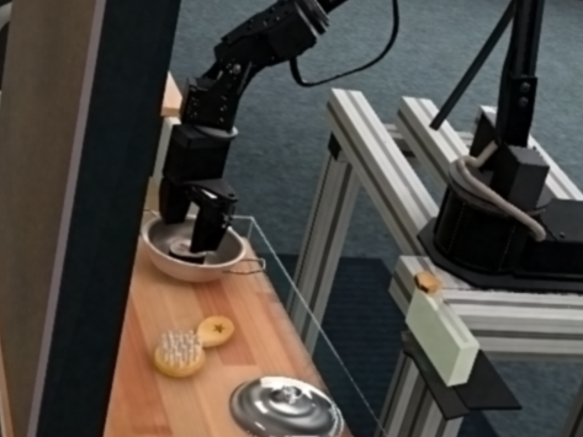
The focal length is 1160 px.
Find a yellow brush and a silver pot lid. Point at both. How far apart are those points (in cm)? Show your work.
Yellow brush: pixel (190, 352), depth ≈ 90.8 cm
Silver pot lid: pixel (285, 427), depth ≈ 87.6 cm
Gap in the image plane ≈ 9.3 cm
Depth gap = 90.8 - 87.6 = 3.2 cm
Total distance = sqrt(gap in the image plane^2 + depth gap^2) = sqrt(9.3^2 + 3.2^2) = 9.8 cm
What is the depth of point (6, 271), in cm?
88.8
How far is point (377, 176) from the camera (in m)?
1.266
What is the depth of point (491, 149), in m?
1.071
